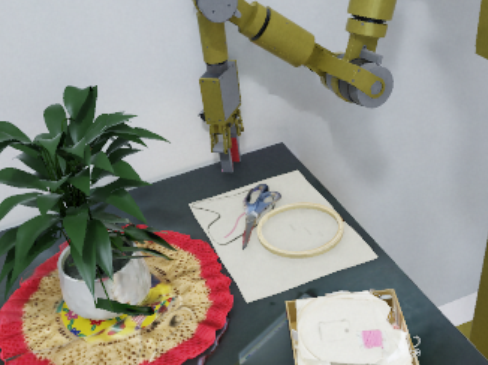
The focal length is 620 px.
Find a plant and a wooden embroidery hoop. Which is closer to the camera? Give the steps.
Plant: at (83, 150), depth ≈ 77.9 cm
Wooden embroidery hoop: at (268, 247), depth ≈ 110.3 cm
Compare the depths: 77.9 < 110.3
Answer: plant
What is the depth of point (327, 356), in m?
0.842
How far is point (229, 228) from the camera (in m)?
1.176
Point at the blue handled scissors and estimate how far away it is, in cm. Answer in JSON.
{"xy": [252, 216], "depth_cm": 118.4}
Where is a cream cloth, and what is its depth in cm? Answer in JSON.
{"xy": [252, 270], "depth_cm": 107.7}
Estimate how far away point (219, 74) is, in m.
1.172
